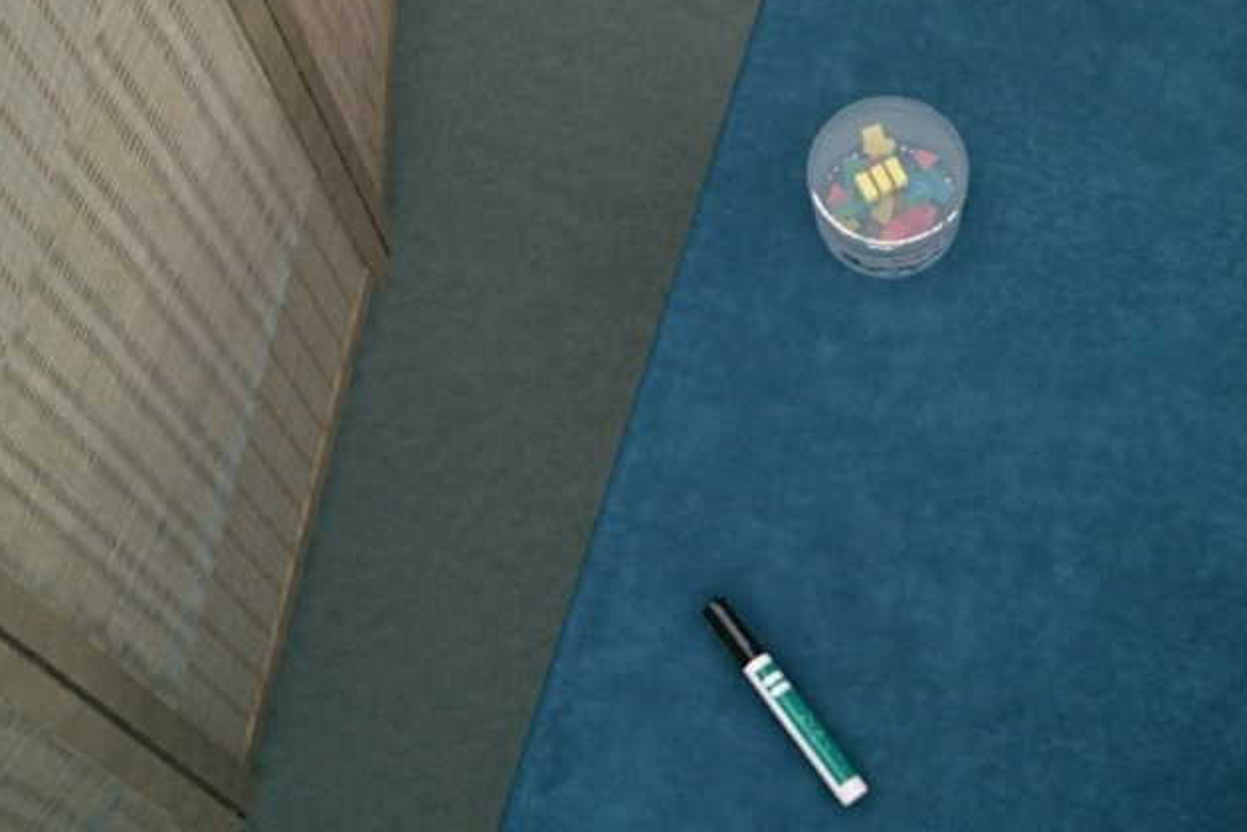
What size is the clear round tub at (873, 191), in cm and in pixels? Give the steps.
Physical size ≈ 11.5 cm
Edges: (888, 97), (888, 279)
Size in pixels = 279 − 97 = 182 px
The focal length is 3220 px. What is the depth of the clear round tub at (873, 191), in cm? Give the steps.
Distance from the camera = focal length × physical size ÷ size in pixels = 3220 × 11.5 ÷ 182 = 203.5 cm
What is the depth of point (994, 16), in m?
2.052
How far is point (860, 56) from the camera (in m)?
2.051
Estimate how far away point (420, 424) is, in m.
2.839
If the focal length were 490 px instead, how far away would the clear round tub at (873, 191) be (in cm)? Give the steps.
Distance from the camera = focal length × physical size ÷ size in pixels = 490 × 11.5 ÷ 182 = 31.0 cm
